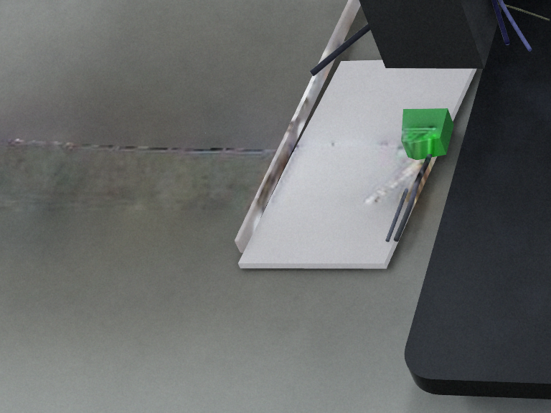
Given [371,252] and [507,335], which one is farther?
[371,252]

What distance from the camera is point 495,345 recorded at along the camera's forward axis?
364.9cm

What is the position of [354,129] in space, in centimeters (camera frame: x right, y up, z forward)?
(11.8, 11.5, 415.6)

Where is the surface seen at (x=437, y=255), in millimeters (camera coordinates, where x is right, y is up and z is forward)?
(219, -67, 3778)

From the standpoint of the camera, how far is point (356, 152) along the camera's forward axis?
4.124m

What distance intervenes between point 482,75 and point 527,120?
0.120 meters

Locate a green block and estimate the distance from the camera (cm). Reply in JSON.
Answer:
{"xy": [425, 135], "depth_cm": 405.2}

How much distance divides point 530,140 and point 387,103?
0.365 m

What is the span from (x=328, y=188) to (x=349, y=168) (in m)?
0.044

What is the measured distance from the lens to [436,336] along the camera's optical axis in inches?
145.18

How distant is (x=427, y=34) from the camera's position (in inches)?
144.66

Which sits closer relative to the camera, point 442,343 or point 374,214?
point 442,343

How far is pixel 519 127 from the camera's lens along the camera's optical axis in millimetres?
3885

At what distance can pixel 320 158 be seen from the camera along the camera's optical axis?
4138 millimetres

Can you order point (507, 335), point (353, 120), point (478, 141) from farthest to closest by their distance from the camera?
point (353, 120) > point (478, 141) > point (507, 335)

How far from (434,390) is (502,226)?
0.261 metres

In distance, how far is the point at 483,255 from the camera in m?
3.754

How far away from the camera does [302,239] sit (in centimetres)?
404.5
